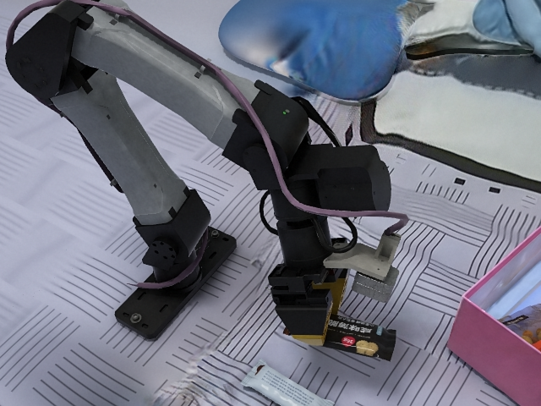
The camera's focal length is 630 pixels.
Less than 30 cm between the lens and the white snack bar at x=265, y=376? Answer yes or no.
No
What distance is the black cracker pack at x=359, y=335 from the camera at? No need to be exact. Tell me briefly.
I'd estimate 72 cm.
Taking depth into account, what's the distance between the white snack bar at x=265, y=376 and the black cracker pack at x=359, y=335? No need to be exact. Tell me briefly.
Straight line: 13 cm.
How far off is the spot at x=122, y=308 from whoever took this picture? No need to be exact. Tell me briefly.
Roughly 86 cm from the viewpoint.
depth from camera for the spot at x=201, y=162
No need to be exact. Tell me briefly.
About 109 cm.
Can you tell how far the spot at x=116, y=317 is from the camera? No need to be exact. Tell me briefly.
Around 85 cm.
